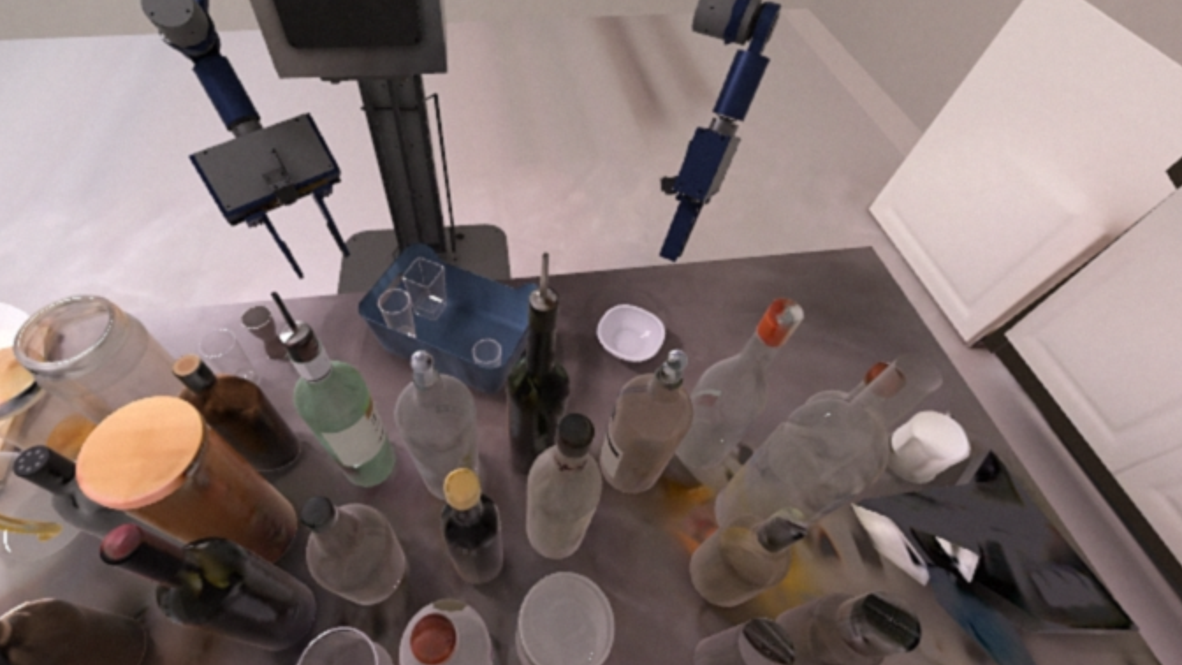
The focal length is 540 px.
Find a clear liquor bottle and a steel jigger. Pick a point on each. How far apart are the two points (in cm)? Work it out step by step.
Clear liquor bottle: pixel (442, 410), depth ≈ 54.8 cm
Steel jigger: pixel (264, 329), depth ≈ 77.6 cm
Gap in the image plane ≈ 30.4 cm
Depth gap = 77.6 - 54.8 = 22.8 cm
Straight-line distance = √(gap in the image plane² + depth gap²) = √(30.4² + 22.8²) = 38.0 cm
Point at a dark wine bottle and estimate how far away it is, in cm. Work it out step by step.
Pixel: (240, 579)
Edge pixels: (225, 637), (249, 551)
Size in pixels = √((249 - 225)² + (637 - 551)²) = 89 px
Real size ≈ 8.3 cm
Depth = focal length × real size / size in pixels = 540 × 8.3 / 89 = 50.4 cm
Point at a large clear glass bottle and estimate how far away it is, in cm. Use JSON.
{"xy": [794, 461], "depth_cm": 51.2}
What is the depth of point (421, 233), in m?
1.560
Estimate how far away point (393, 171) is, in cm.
141.5
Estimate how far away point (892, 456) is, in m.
0.751
